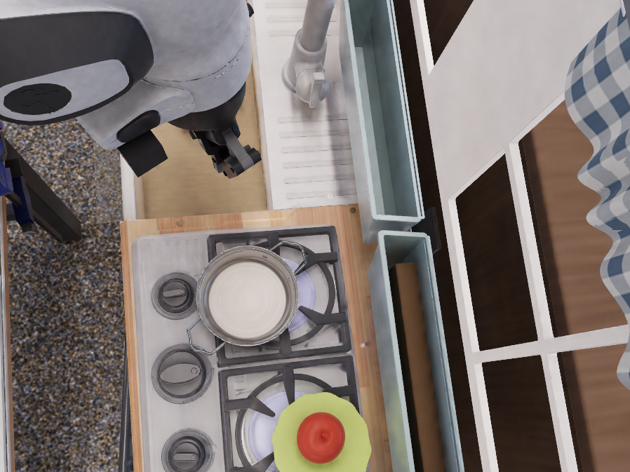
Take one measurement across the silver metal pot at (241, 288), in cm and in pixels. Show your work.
Actual size ≈ 9.9 cm
Edges: (196, 287), (297, 308)
Apparent size = √((297 − 196)² + (308 − 287)²) = 103 px
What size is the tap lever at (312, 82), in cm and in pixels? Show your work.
Actual size ≈ 3.9 cm
Edges: (312, 69), (312, 107)
Apparent size = 107 − 69 = 38 px
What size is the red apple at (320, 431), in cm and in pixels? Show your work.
Actual size ≈ 4.7 cm
Edges: (320, 411), (320, 464)
Apparent size = 464 − 411 = 53 px
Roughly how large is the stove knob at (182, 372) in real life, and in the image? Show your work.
Actual size ≈ 4.7 cm
Edges: (163, 392), (199, 356)
Apparent size = √((199 − 163)² + (392 − 356)²) = 51 px
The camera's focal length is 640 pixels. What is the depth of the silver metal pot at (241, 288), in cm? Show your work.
Distance = focal length × actual size / apparent size = 640 × 9.9 / 103 = 61.5 cm
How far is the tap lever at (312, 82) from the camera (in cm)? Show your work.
Distance = focal length × actual size / apparent size = 640 × 3.9 / 38 = 65.7 cm
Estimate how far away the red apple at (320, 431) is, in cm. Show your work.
Distance = focal length × actual size / apparent size = 640 × 4.7 / 53 = 56.8 cm
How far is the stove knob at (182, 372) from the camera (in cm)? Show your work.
Distance = focal length × actual size / apparent size = 640 × 4.7 / 51 = 59.0 cm
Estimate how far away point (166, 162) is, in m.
0.795
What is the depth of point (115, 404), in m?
1.131
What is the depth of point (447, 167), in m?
0.493
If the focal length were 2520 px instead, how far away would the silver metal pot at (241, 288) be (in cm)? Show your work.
Distance = focal length × actual size / apparent size = 2520 × 9.9 / 103 = 242.2 cm
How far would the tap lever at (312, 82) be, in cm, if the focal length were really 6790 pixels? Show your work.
Distance = focal length × actual size / apparent size = 6790 × 3.9 / 38 = 696.9 cm
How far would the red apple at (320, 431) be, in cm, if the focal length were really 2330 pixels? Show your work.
Distance = focal length × actual size / apparent size = 2330 × 4.7 / 53 = 206.6 cm
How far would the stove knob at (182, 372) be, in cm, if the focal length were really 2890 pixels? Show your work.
Distance = focal length × actual size / apparent size = 2890 × 4.7 / 51 = 266.3 cm
